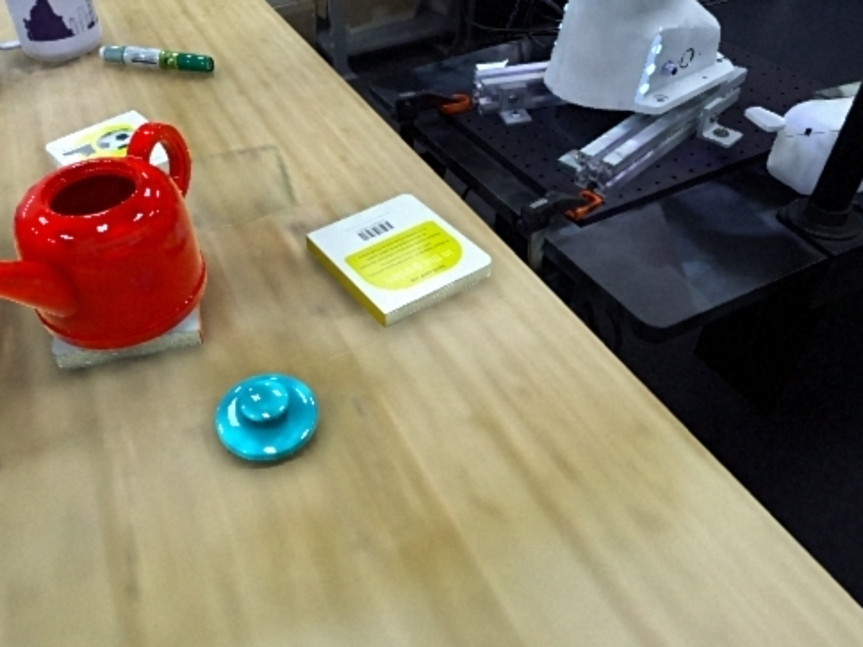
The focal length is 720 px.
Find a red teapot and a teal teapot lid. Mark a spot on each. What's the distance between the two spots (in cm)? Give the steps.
Red teapot: pixel (95, 225), depth ~ 39.3 cm
Teal teapot lid: pixel (252, 414), depth ~ 38.0 cm
Difference in the image plane ~ 13.4 cm
Depth difference = 39.3 - 38.0 = 1.3 cm
Straight-line distance = sqrt(difference in the image plane**2 + depth difference**2) = sqrt(13.4**2 + 1.3**2) = 13.5 cm
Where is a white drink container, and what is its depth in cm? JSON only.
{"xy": [54, 25], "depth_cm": 76.5}
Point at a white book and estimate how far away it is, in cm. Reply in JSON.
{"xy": [384, 259], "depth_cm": 48.5}
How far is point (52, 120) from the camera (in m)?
0.694
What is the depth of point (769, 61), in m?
1.003
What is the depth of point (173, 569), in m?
0.341
